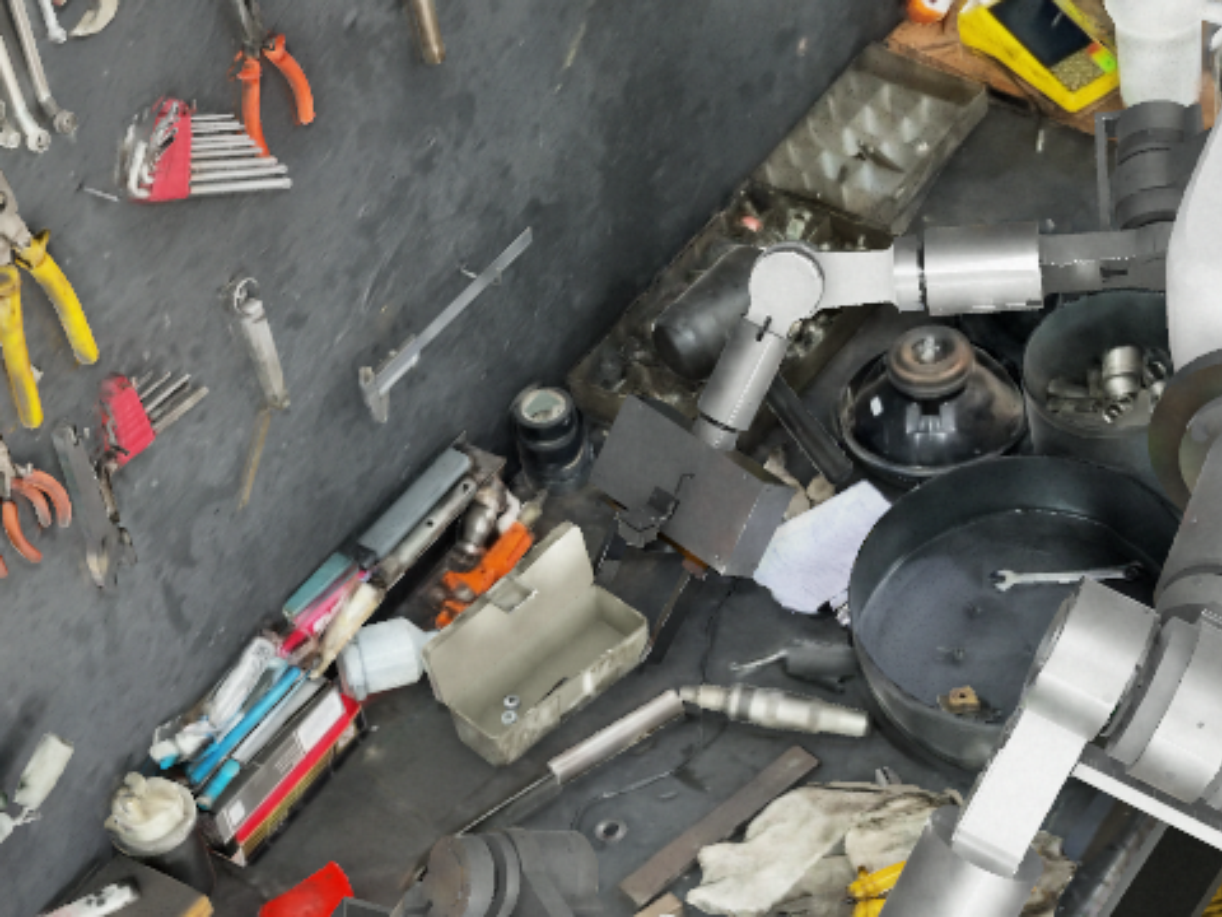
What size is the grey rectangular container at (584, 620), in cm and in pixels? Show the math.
Real size ≈ 16.7 cm
Opposite edges: (451, 710), (605, 589)
Size in the image = √((605 − 451)² + (710 − 589)²) = 196 px
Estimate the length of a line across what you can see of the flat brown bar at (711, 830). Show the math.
Real size ≈ 19.0 cm
Opposite edges: (628, 896), (809, 754)
Size in the image = √((809 − 628)² + (896 − 754)²) = 230 px
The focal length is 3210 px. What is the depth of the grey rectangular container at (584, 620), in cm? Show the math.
Distance = focal length × real size / size in the image = 3210 × 16.7 / 196 = 273.5 cm
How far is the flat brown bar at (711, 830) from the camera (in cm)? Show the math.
Distance = focal length × real size / size in the image = 3210 × 19.0 / 230 = 265.2 cm
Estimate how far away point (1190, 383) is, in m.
1.947
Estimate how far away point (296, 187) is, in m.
2.438
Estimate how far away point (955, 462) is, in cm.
274.5
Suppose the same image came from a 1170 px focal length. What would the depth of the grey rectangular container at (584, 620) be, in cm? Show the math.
Distance = focal length × real size / size in the image = 1170 × 16.7 / 196 = 99.7 cm
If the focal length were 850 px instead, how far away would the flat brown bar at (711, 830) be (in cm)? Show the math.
Distance = focal length × real size / size in the image = 850 × 19.0 / 230 = 70.2 cm
